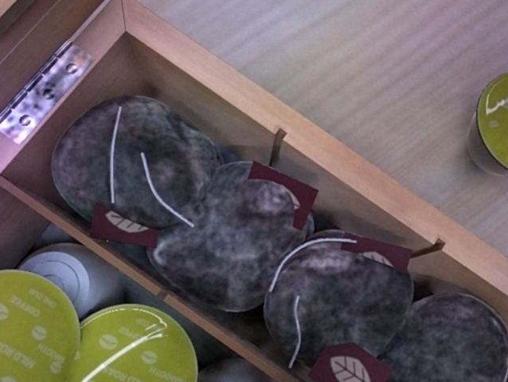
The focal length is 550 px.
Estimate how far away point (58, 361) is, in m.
0.195
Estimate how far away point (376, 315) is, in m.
0.205
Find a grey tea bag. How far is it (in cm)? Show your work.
Position in the image: (113, 168)
Endpoints: (83, 217), (181, 114)
Apparent size = √((181 − 83)² + (217 − 114)²) = 142 px
Physical size ≈ 5.5 cm
Depth = focal length × physical size / apparent size = 550 × 5.5 / 142 = 21.3 cm
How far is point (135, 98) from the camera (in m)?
0.218
